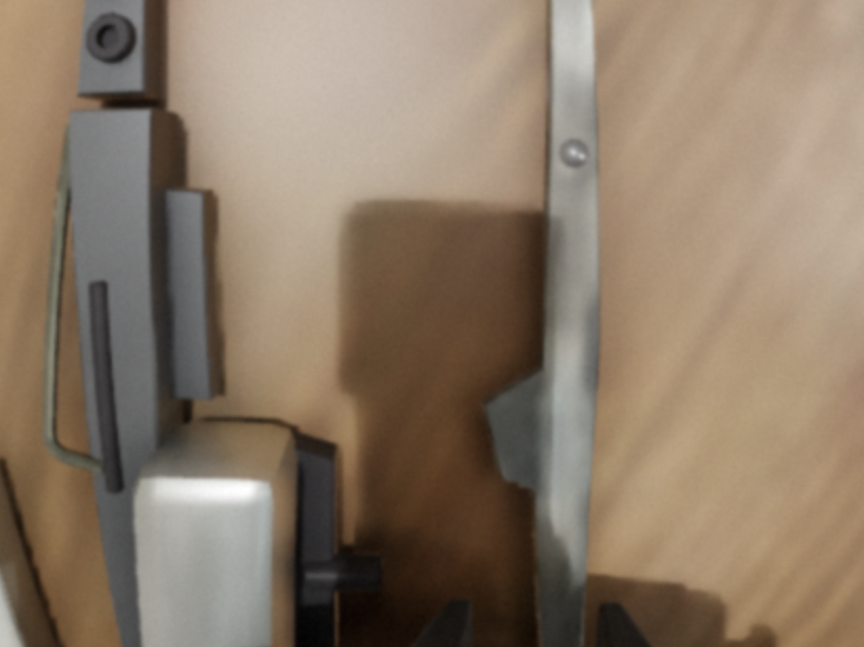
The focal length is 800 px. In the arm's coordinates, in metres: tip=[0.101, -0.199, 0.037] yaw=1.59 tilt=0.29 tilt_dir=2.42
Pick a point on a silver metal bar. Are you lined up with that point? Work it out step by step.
Silver metal bar: pixel (532, 420)
Spot straight below the gripper: (524, 604)
Offset right in the image ≈ 0.000 m
Offset up in the image ≈ 0.030 m
Image right, in the arm's axes = (cos(yaw), sin(yaw)) = (cos(1.59), sin(1.59)) = (-0.019, 1.000)
Image up, in the arm's axes = (-sin(yaw), cos(yaw)) = (-1.000, -0.019)
Move = offset right × image right + offset up × image up = 0.000 × (-0.019, 1.000) + 0.030 × (-1.000, -0.019) = (-0.030, -0.001) m
Goal = tip + move = (0.101, -0.199) + (-0.030, -0.001) = (0.071, -0.200) m
Distance to move = √((-0.030)² + (-0.001)²) = 0.030 m
Lined up (within 0.02 m)? 0.030 ≥ 0.02, so no
